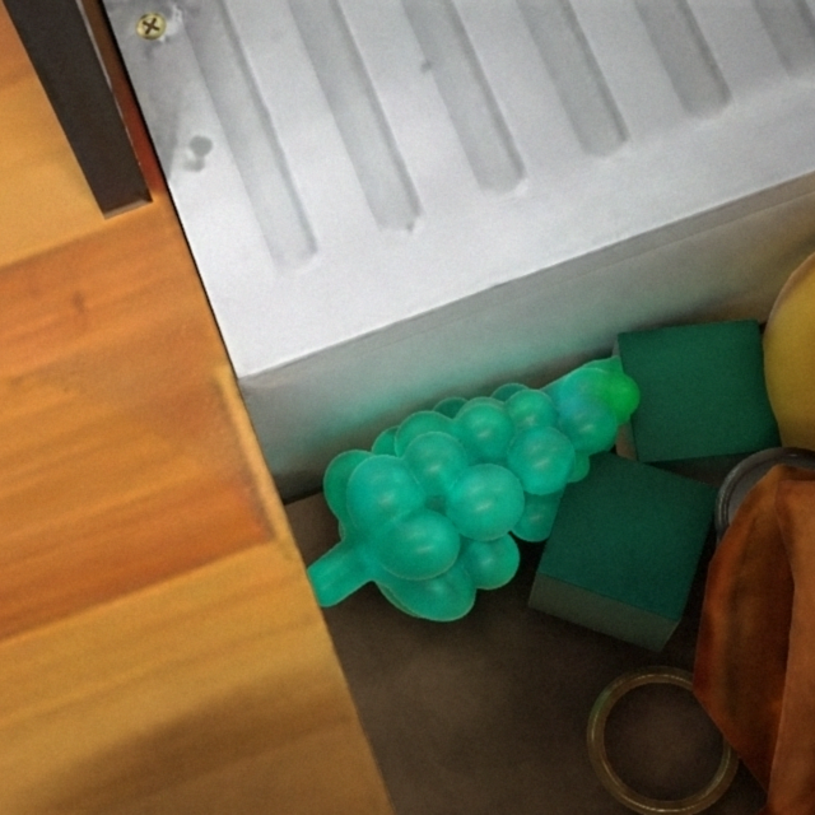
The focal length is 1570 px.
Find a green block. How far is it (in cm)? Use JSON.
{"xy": [634, 526], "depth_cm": 31.5}
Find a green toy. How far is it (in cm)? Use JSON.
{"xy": [452, 503], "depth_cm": 30.8}
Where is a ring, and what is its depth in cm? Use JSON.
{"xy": [601, 759], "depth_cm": 32.2}
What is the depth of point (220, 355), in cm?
25.7
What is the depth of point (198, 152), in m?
0.266
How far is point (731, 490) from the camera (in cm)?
31.2
